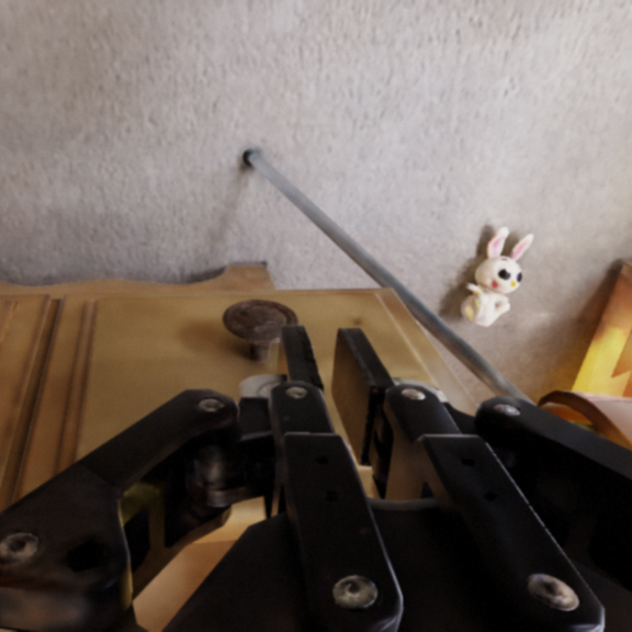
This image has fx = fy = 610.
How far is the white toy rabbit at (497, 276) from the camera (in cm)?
77.6
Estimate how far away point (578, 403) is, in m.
0.393
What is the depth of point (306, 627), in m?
0.076
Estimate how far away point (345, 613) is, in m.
0.071
